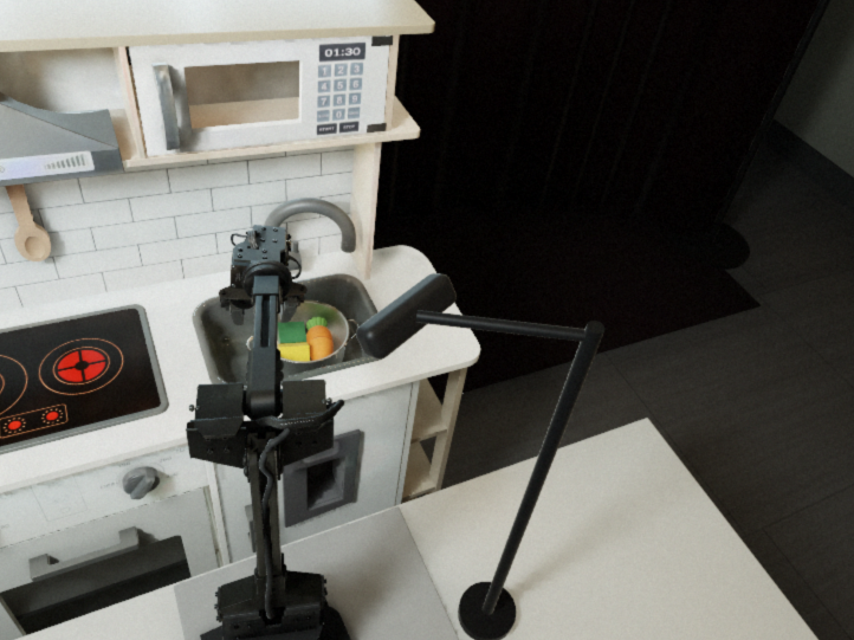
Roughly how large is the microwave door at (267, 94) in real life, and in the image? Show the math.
Real size: about 26.8 cm
Endpoints: (137, 101), (386, 88)
Size in the image = sqrt((386 - 137)^2 + (101 - 88)^2) = 249 px
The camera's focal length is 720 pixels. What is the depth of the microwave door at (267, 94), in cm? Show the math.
Depth = focal length * real size / size in the image = 720 * 26.8 / 249 = 77.5 cm
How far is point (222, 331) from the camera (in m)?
1.018
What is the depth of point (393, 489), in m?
1.164
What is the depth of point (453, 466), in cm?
152.7
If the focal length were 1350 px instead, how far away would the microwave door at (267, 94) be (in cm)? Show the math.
Depth = focal length * real size / size in the image = 1350 * 26.8 / 249 = 145.3 cm
